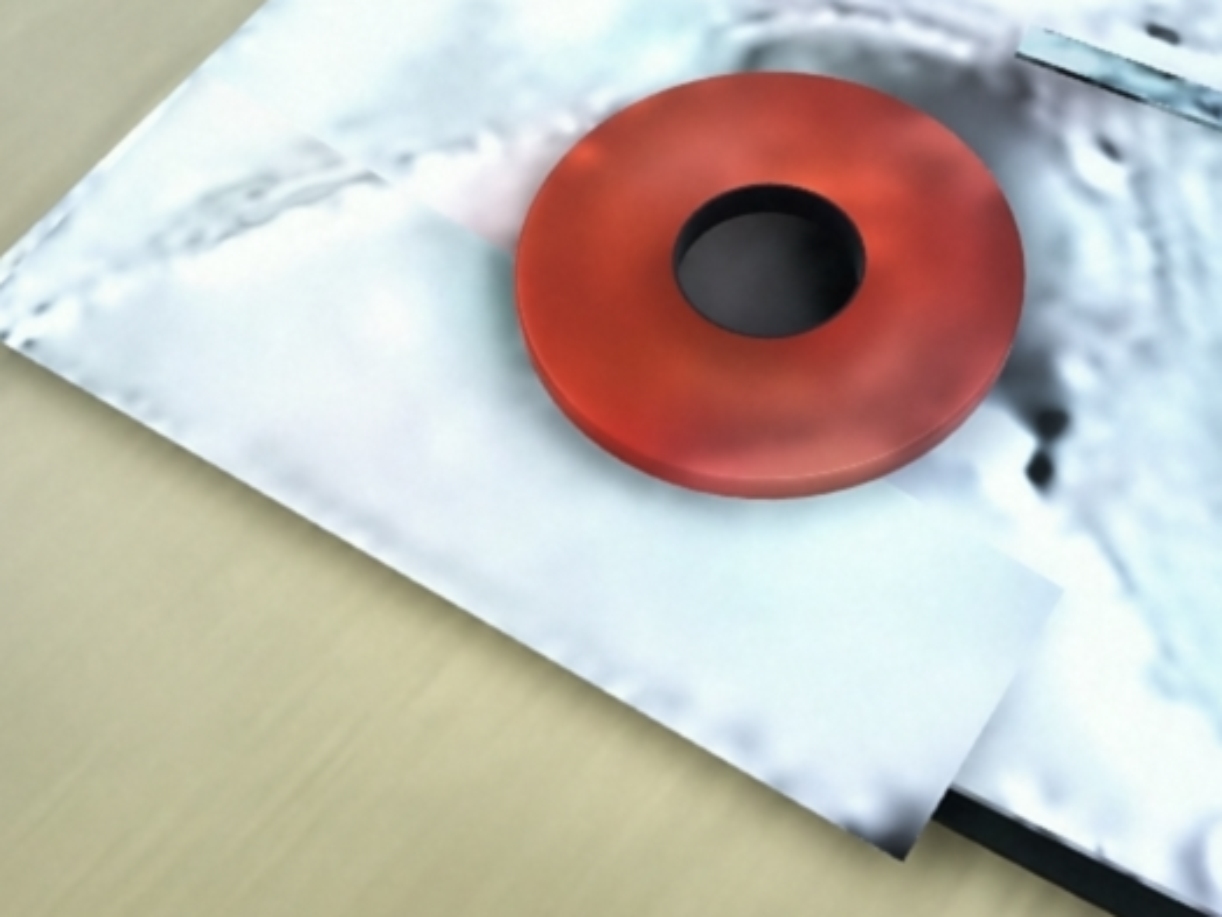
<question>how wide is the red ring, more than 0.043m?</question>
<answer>yes</answer>
